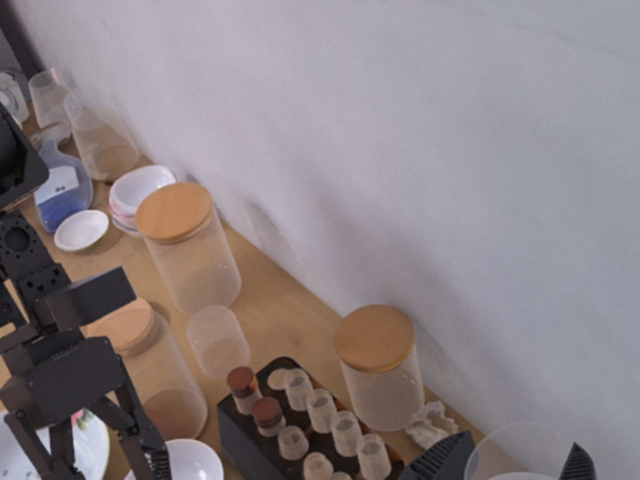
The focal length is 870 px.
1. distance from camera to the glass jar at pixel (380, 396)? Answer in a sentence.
The scene depth at the glass jar at pixel (380, 396) is 93.3 centimeters.
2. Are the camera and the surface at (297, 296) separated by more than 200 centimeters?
No
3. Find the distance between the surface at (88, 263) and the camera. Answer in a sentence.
The surface at (88, 263) lies at roughly 128.6 centimeters from the camera.
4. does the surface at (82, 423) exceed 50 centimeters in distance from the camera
Yes
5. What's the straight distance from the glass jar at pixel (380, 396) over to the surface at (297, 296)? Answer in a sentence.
The 3D distance between the glass jar at pixel (380, 396) and the surface at (297, 296) comes to 26.3 centimeters.
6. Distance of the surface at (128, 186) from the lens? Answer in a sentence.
Measured from the camera, the surface at (128, 186) is 129.9 centimeters away.
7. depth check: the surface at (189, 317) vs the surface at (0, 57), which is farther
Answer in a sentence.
Checking the surface at (189, 317) against the surface at (0, 57), the farther from the camera turns out to be the surface at (0, 57).
